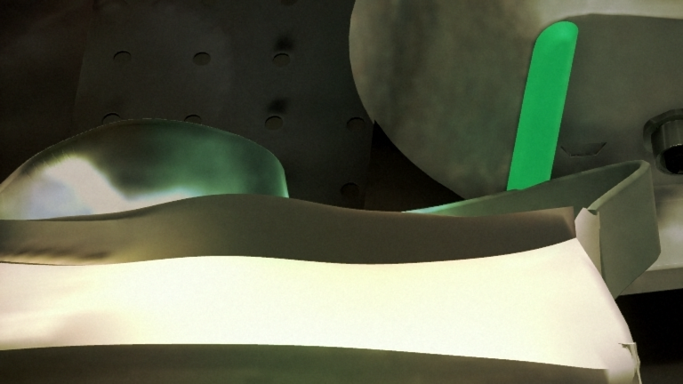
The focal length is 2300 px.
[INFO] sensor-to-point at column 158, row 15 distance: 29.3 in.
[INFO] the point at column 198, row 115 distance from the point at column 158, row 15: 1.7 in.
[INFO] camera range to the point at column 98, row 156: 21.4 in.
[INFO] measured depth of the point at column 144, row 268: 17.1 in.
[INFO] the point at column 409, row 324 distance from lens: 15.9 in.
